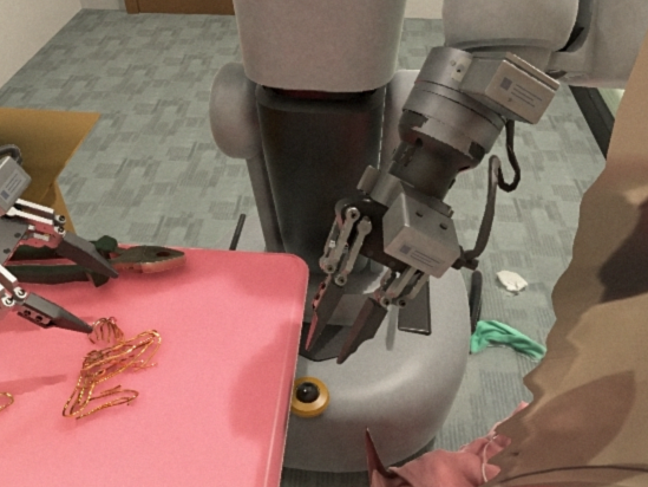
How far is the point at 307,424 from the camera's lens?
0.95 metres

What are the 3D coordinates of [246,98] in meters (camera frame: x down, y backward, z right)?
(-0.173, -0.713, -0.094)

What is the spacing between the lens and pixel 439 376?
1004 millimetres

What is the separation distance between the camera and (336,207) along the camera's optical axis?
1.506ft

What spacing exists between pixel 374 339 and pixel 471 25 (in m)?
0.69

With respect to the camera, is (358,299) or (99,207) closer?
(358,299)

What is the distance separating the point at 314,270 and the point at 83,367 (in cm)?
55.8

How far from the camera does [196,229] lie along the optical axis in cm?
166.3

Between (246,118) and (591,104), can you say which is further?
(591,104)

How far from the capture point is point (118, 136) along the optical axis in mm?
2042

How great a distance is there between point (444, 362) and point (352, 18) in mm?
635

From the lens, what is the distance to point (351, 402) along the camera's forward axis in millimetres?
944

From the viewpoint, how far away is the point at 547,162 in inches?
76.41

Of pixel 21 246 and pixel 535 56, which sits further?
pixel 21 246

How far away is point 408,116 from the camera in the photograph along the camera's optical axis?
0.44m

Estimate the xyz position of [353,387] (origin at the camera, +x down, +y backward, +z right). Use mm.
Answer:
(236, -959, 48)

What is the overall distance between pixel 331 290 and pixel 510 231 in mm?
1325
